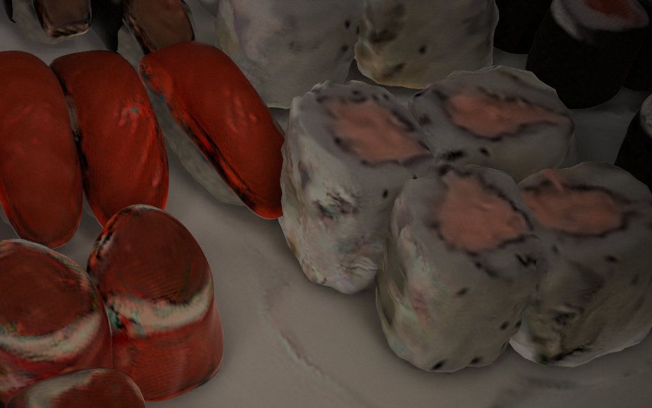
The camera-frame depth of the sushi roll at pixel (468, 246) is 13.1 inches.
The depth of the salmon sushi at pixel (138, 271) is 12.7 inches.
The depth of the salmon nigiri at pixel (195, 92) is 14.8 inches.
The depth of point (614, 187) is 13.9 inches.
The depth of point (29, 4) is 16.0 inches.
